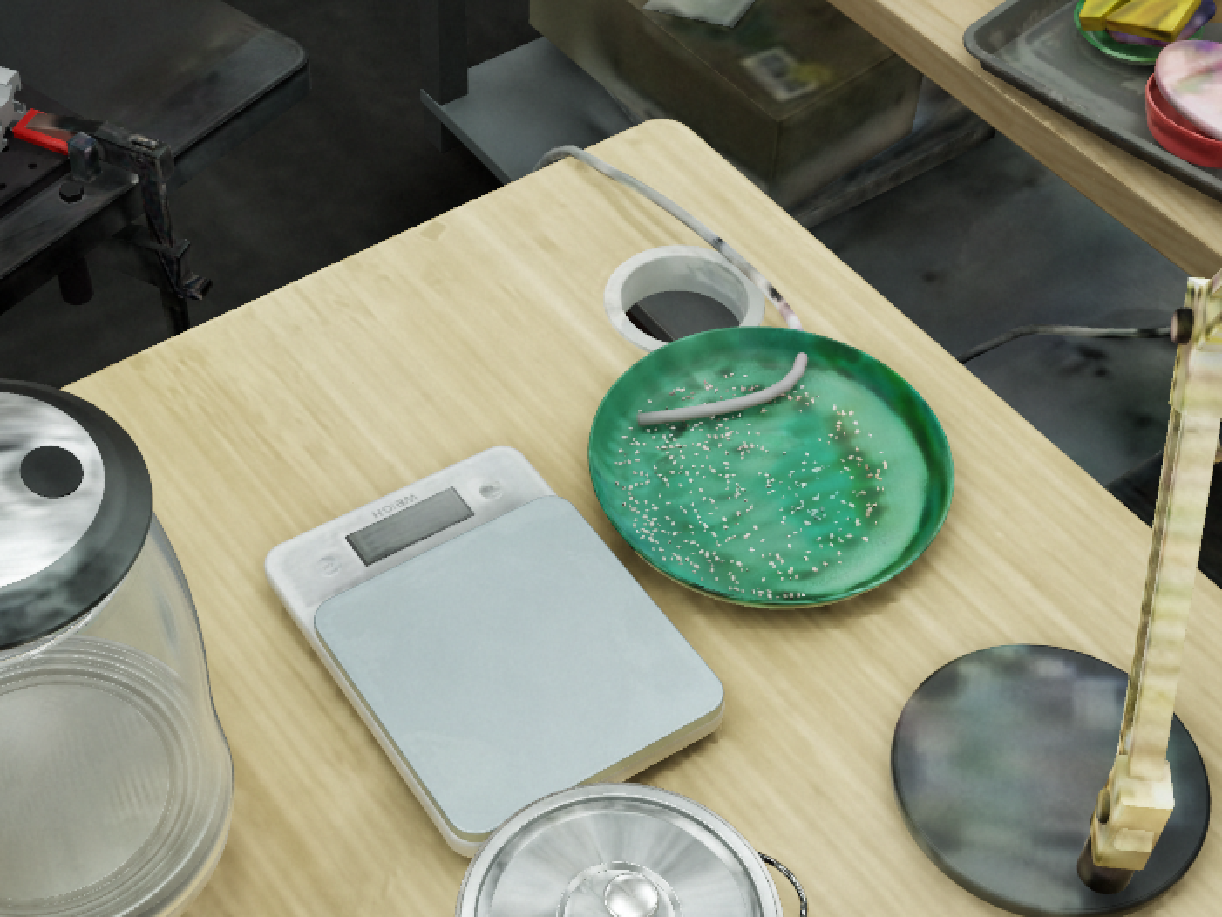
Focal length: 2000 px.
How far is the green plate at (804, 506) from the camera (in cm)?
104.4
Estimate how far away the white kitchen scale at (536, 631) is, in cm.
100.7
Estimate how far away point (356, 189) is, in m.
2.31
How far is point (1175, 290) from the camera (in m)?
2.12
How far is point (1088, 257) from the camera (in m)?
2.15
